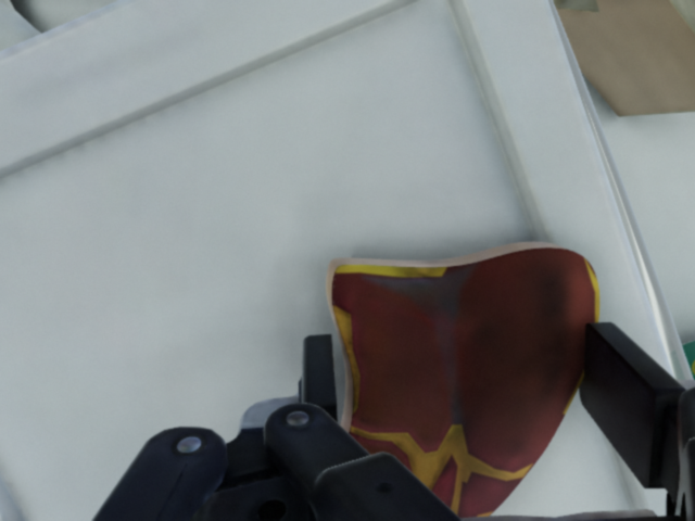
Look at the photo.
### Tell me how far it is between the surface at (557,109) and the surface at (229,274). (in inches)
3.6 inches.

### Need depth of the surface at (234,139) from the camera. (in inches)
6.6 inches.

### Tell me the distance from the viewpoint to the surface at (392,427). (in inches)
6.5 inches.

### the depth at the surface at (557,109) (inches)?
6.6 inches.

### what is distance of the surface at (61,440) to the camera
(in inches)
7.0 inches.

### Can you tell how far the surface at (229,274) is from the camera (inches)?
6.8 inches.

